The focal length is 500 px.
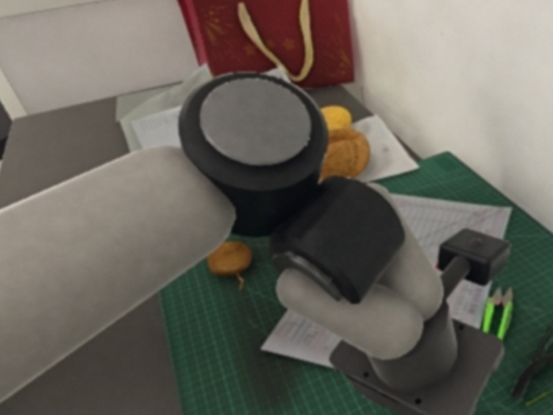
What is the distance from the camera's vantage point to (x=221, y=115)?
23.7cm

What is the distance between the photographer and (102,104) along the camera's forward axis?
1.22m

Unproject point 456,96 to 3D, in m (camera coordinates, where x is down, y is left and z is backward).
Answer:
(-0.167, -0.269, -0.715)

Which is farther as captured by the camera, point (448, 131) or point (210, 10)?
point (210, 10)

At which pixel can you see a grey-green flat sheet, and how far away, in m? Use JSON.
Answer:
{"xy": [180, 95], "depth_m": 1.073}

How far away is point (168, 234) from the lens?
224mm

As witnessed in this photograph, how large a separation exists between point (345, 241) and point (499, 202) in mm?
474

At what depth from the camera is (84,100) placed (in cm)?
125.2

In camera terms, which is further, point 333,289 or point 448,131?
point 448,131

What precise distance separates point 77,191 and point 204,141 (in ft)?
0.16

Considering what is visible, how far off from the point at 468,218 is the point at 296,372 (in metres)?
0.29

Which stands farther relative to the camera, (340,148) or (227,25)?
(227,25)

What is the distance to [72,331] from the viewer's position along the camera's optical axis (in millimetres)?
217

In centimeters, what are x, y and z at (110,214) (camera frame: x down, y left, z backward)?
(0.4, 5.6, -21.9)

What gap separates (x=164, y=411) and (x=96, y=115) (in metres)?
0.79

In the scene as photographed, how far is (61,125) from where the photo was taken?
1164 mm

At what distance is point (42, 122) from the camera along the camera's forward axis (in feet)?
3.91

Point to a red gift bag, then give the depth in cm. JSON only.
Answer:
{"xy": [245, 37], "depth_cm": 102.5}

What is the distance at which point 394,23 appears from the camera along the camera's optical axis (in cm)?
85.5
